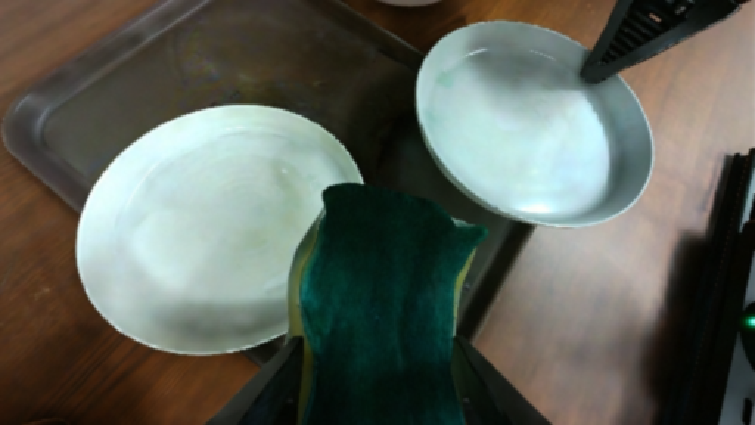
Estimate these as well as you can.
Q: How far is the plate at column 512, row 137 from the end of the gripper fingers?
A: 194 millimeters.
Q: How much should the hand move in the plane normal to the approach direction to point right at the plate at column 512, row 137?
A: Right: 107 millimeters, then up: 57 millimeters.
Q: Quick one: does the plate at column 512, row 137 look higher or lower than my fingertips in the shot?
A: Higher.
